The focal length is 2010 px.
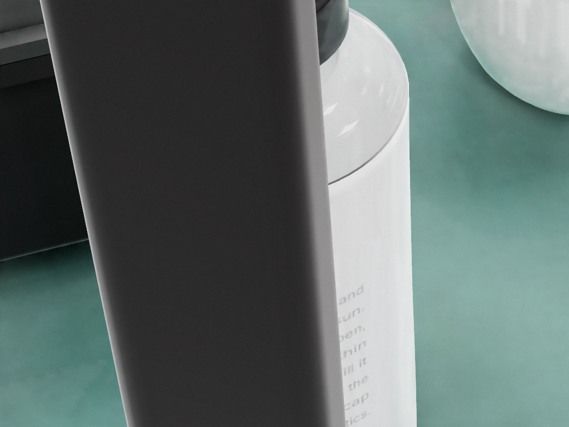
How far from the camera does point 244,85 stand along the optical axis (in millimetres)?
305

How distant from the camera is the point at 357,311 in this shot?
480mm

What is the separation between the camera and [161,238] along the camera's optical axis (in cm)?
33.6

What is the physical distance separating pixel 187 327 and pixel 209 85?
0.200ft

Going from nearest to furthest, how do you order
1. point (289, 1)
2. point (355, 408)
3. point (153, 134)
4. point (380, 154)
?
point (289, 1) → point (153, 134) → point (380, 154) → point (355, 408)

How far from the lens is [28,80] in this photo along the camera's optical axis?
0.564m

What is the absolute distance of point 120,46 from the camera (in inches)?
11.99

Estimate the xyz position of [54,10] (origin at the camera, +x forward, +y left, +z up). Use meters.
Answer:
(0.302, 0.035, 0.031)

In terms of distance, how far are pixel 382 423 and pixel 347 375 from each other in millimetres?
29

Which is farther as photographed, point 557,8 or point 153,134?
point 557,8

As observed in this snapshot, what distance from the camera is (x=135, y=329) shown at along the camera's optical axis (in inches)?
14.02

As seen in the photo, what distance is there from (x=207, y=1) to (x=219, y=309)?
0.234ft

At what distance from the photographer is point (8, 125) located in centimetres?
58.3

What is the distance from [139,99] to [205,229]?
0.030m

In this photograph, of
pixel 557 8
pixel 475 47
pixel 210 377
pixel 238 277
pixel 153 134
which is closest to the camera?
pixel 153 134

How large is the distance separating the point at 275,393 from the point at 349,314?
118 mm

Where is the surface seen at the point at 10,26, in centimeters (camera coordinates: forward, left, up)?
(55.5, 7.6, 5.2)

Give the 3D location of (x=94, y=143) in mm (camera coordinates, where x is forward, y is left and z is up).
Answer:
(322, 30, 11)

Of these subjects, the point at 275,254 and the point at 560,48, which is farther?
the point at 560,48

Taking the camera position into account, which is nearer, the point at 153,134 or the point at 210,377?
the point at 153,134

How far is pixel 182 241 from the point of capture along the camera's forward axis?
0.336 metres

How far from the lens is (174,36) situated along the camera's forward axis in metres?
0.301

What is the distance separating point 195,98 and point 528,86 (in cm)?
35.3
